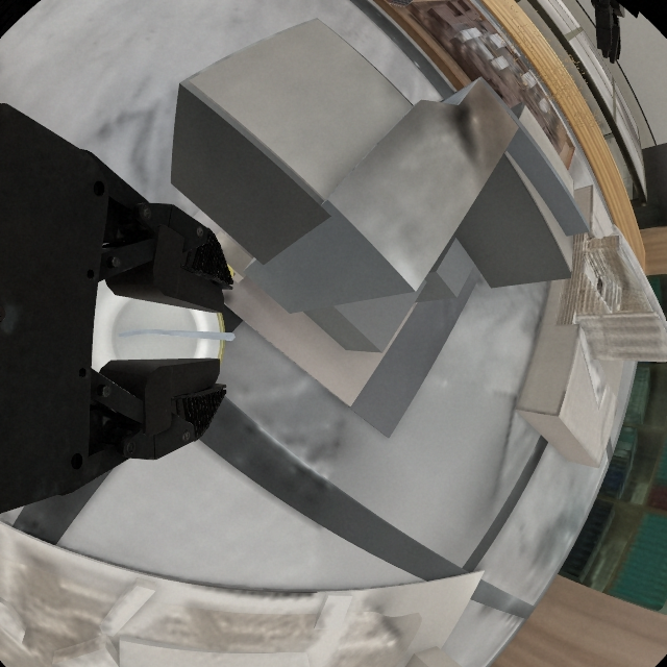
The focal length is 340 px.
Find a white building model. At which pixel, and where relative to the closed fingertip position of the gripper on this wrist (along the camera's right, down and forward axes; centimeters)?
[595,301], offset (52.5, -5.6, 26.2)

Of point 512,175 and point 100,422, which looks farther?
point 512,175

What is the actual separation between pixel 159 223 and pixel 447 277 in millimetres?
252

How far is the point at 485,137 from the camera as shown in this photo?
0.154 meters

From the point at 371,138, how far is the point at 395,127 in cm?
1.3

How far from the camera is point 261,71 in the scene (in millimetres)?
101

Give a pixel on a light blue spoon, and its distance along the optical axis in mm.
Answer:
(178, 334), 206 mm

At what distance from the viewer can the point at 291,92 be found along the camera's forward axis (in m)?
0.107

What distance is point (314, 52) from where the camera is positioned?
0.112m

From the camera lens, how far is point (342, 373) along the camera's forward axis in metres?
0.343

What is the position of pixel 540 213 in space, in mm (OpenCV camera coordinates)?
(164, -95, 219)

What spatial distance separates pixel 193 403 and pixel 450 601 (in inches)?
23.60

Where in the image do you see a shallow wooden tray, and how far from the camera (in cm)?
[409,23], 39.8 cm

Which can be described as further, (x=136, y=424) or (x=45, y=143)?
(x=136, y=424)

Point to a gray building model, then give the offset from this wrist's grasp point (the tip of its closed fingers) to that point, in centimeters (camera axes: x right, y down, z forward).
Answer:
[321, 242], offset (6.6, -3.9, -5.9)

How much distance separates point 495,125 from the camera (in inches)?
6.34

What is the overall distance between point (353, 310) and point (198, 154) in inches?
6.96

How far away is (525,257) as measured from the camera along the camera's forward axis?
0.863 ft

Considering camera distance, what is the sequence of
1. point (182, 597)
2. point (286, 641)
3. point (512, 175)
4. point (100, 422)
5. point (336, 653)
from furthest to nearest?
point (336, 653)
point (286, 641)
point (182, 597)
point (512, 175)
point (100, 422)

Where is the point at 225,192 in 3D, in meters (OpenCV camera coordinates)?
(-0.051, -0.067, 0.144)

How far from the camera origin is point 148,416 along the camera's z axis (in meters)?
0.109
